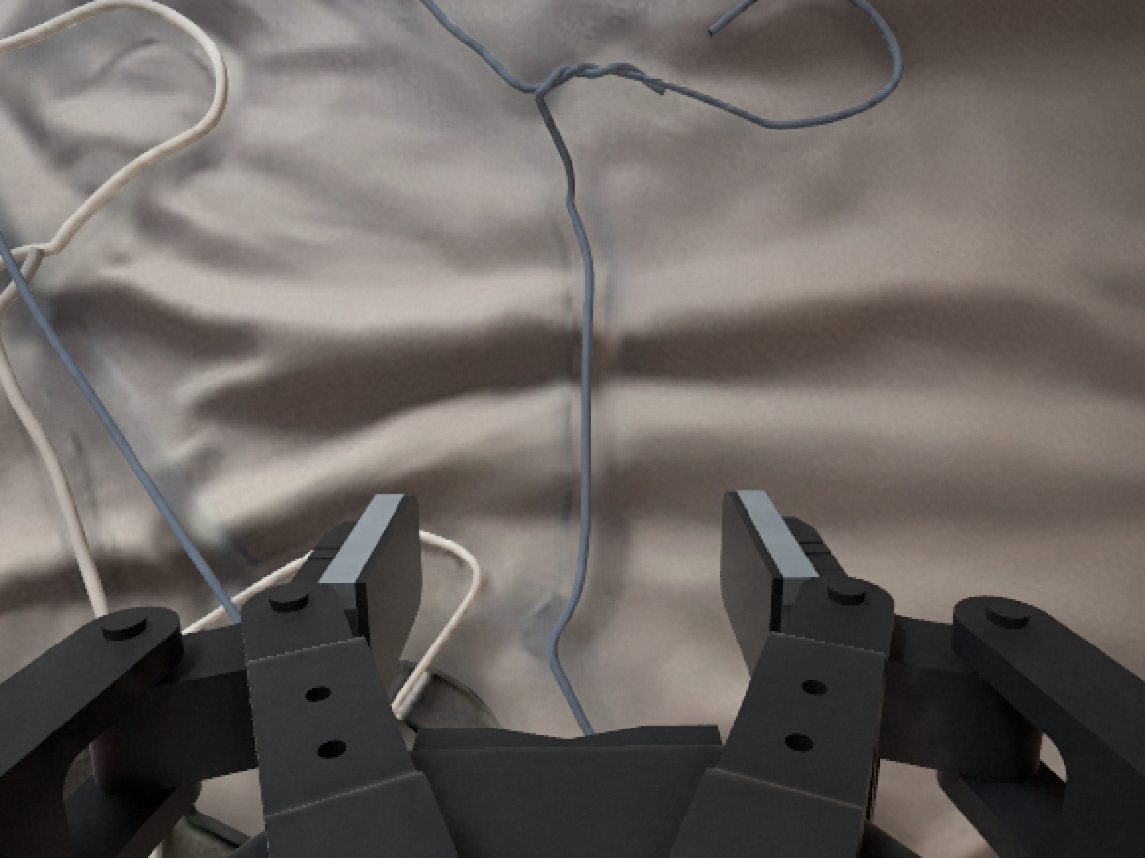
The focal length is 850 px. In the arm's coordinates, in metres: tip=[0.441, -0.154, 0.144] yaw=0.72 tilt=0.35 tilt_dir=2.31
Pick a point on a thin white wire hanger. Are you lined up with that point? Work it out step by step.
Thin white wire hanger: pixel (463, 607)
Spot straight below the gripper: (573, 525)
Gap right in the picture ~ -0.026 m
Gap up in the picture ~ -0.019 m
Picture right, in the arm's axes = (cos(yaw), sin(yaw)) = (cos(0.72), sin(0.72)) = (0.752, 0.659)
Picture up, in the arm's axes = (-sin(yaw), cos(yaw)) = (-0.659, 0.752)
Move = gap right * picture right + gap up * picture up = -0.026 * (0.752, 0.659) + (-0.019) * (-0.659, 0.752) = (-0.007, -0.031) m
Target = tip + move = (0.441, -0.154) + (-0.007, -0.031) = (0.434, -0.185) m
Distance to move = sqrt((-0.007)**2 + (-0.031)**2) = 0.032 m
Lined up (within 0.02 m)? 0.032 >= 0.02, so no
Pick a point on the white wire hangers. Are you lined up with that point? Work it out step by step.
White wire hangers: pixel (117, 180)
Spot straight below the gripper: (573, 525)
Gap right in the picture ~ -0.117 m
Gap up in the picture ~ 0.089 m
Picture right, in the arm's axes = (cos(yaw), sin(yaw)) = (cos(0.72), sin(0.72)) = (0.752, 0.659)
Picture up, in the arm's axes = (-sin(yaw), cos(yaw)) = (-0.659, 0.752)
Move = gap right * picture right + gap up * picture up = -0.117 * (0.752, 0.659) + 0.089 * (-0.659, 0.752) = (-0.147, -0.010) m
Target = tip + move = (0.441, -0.154) + (-0.147, -0.010) = (0.294, -0.164) m
Distance to move = sqrt((-0.147)**2 + (-0.010)**2) = 0.147 m
Lined up (within 0.02 m)? 0.147 >= 0.02, so no
